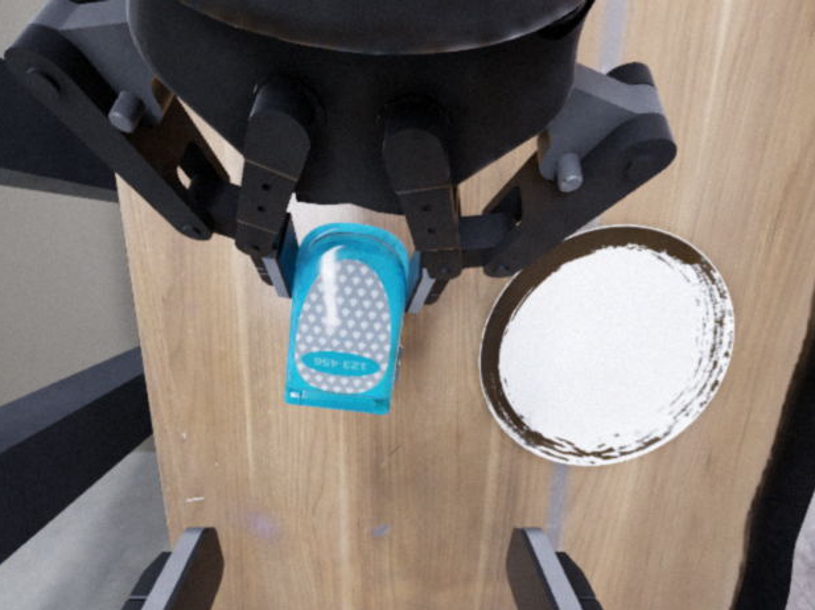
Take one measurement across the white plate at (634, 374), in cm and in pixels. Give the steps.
Real size ≈ 26.4 cm
Edge pixels: (498, 423), (717, 269)
Apparent size = sqrt((717 - 498)^2 + (423 - 269)^2) = 268 px
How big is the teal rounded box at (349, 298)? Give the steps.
Real size ≈ 8.6 cm
Edge pixels: (339, 410), (356, 223)
Apparent size = sqrt((356 - 339)^2 + (410 - 223)^2) = 188 px
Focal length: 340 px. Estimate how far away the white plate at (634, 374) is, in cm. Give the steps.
Depth = focal length * real size / apparent size = 340 * 26.4 / 268 = 33.5 cm
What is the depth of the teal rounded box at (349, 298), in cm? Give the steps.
Depth = focal length * real size / apparent size = 340 * 8.6 / 188 = 15.6 cm
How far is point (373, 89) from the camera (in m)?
0.06
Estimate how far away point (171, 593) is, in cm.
7.8
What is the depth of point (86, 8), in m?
0.07
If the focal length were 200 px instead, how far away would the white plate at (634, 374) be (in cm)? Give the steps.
Depth = focal length * real size / apparent size = 200 * 26.4 / 268 = 19.7 cm
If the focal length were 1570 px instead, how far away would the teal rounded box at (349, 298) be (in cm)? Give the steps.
Depth = focal length * real size / apparent size = 1570 * 8.6 / 188 = 71.8 cm
